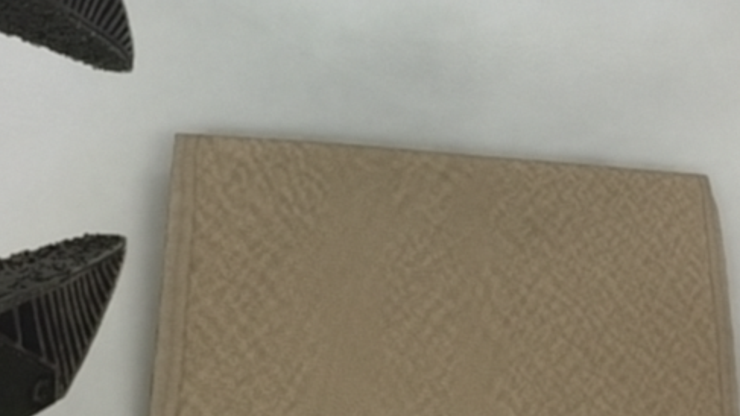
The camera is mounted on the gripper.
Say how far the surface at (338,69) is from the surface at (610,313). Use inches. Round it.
9 in
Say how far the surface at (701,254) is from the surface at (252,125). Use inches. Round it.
11 in
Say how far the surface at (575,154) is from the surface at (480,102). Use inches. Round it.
3 in
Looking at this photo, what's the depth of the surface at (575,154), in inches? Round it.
18 in
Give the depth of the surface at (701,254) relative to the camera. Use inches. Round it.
17 in
